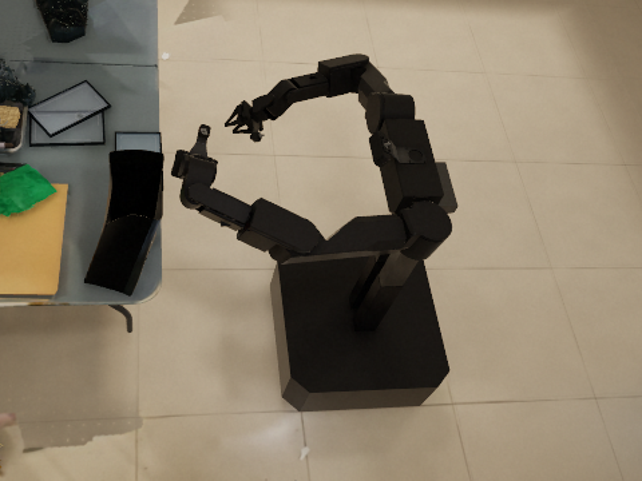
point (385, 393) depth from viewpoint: 2.6 m.
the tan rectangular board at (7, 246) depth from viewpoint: 2.0 m.
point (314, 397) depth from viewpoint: 2.5 m.
